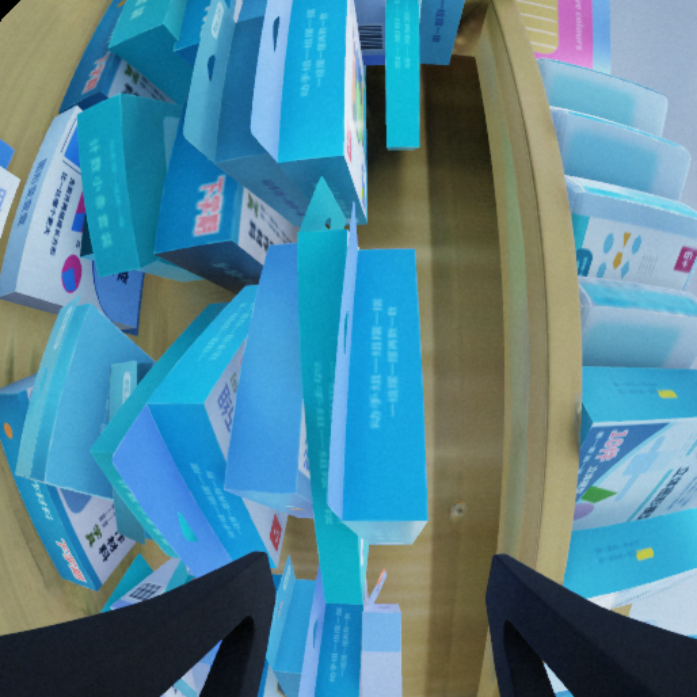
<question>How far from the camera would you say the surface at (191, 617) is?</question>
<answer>3.9 cm</answer>
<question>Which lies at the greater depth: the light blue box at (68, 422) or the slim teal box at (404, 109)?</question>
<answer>The slim teal box</answer>
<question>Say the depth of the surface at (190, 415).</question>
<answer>12.3 cm</answer>
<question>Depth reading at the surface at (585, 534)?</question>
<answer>20.5 cm</answer>
